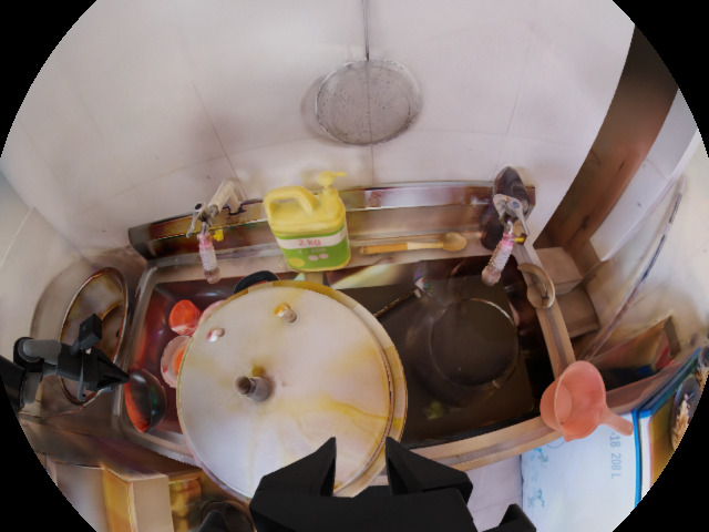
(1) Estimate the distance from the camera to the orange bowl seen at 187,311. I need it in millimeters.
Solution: Roughly 712mm.
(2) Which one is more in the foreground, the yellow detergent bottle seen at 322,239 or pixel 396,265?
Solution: The yellow detergent bottle seen at 322,239.
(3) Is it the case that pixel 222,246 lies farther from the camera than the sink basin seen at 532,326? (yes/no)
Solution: Yes.
